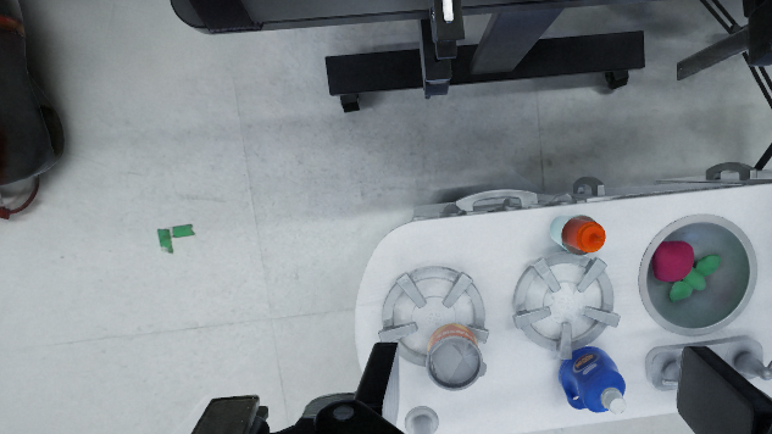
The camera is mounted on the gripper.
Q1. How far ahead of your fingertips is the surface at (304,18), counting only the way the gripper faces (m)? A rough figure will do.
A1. 0.18 metres

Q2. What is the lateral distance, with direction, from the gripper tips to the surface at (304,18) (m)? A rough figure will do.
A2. Left 0.12 metres

